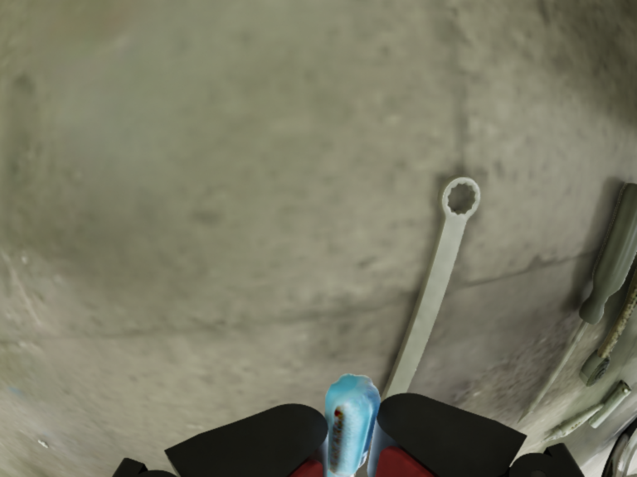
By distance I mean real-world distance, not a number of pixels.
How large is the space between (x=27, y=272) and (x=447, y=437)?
244mm

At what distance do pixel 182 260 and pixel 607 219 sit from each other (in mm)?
290

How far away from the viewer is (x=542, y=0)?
0.12 meters

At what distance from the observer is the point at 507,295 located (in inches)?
7.49

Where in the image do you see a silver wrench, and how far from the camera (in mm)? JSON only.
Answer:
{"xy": [434, 291], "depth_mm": 173}

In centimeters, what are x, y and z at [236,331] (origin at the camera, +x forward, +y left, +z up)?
(17.9, 4.7, -5.4)

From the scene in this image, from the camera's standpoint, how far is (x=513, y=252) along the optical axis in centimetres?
17.7

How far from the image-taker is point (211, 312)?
0.567ft

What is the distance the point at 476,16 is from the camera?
123 millimetres

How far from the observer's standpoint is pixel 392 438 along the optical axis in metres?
0.09

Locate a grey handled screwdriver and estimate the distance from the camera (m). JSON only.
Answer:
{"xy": [612, 272], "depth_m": 0.167}

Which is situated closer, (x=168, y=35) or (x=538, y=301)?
(x=168, y=35)

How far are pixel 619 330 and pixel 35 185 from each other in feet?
1.55

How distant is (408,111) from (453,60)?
3.6 centimetres

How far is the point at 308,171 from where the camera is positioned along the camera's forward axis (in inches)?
5.83

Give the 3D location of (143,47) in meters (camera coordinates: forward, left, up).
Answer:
(0.117, 0.080, 0.088)

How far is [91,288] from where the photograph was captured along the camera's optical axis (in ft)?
0.53

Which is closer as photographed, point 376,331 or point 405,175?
point 405,175

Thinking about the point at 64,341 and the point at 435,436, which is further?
the point at 64,341

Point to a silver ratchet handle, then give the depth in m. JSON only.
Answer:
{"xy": [600, 363], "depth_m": 0.222}
